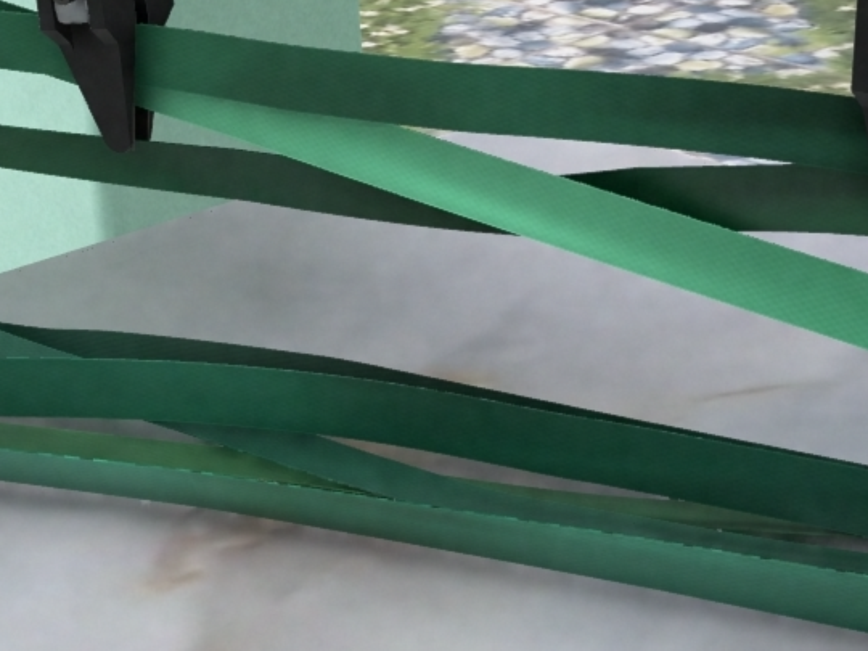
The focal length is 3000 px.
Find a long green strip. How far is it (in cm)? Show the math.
Pixel: (683, 246)
Opposite edges: (608, 265), (630, 198)
Apparent size = √((630 − 608)² + (265 − 198)²) = 71 px
True size ≈ 1.6 cm
Depth = focal length × true size / apparent size = 3000 × 1.6 / 71 = 67.6 cm
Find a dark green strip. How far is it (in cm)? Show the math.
Pixel: (516, 103)
Opposite edges: (501, 134), (509, 66)
Apparent size = √((509 − 501)² + (134 − 66)²) = 68 px
True size ≈ 1.6 cm
Depth = focal length × true size / apparent size = 3000 × 1.6 / 68 = 70.6 cm
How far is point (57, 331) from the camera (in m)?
0.821
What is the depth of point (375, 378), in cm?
76.6
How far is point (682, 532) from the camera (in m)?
0.696
